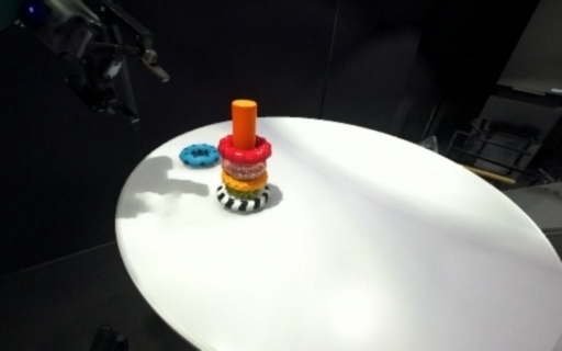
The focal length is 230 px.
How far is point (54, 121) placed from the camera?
3.841 feet

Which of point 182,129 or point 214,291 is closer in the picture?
point 214,291

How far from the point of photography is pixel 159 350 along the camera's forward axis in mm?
1135

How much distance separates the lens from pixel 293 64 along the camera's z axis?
1799mm

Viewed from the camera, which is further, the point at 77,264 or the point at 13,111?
the point at 77,264

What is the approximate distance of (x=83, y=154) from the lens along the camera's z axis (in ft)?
4.282

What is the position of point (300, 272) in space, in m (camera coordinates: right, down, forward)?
(0.028, 0.141, 0.336)

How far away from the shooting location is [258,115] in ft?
6.030

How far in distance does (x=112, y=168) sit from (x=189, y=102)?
0.618 m

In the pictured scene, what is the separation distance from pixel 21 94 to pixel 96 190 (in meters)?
0.588

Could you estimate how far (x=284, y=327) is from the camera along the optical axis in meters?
0.271

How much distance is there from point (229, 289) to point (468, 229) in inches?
18.07

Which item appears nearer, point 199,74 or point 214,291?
point 214,291

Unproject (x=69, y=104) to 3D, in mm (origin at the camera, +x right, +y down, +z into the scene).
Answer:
(-1069, -358, 1174)

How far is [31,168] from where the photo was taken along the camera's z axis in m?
1.206

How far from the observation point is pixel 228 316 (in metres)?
0.276

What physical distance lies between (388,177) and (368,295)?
14.59 inches
